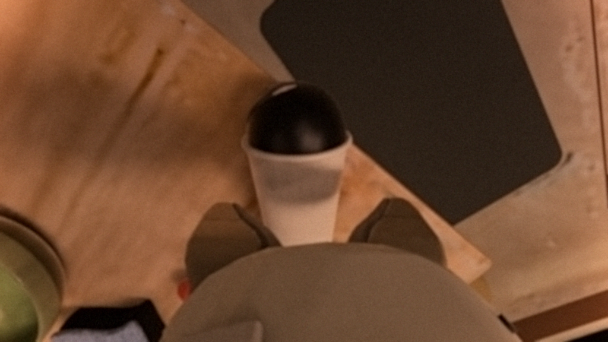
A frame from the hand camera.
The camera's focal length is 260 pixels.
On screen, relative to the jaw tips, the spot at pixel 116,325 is lower.
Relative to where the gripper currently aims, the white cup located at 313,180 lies 0 cm right and 2 cm up.
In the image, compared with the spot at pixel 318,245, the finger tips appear higher.
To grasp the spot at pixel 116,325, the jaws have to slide left.
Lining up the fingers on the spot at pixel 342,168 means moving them 3 cm right and 2 cm up.
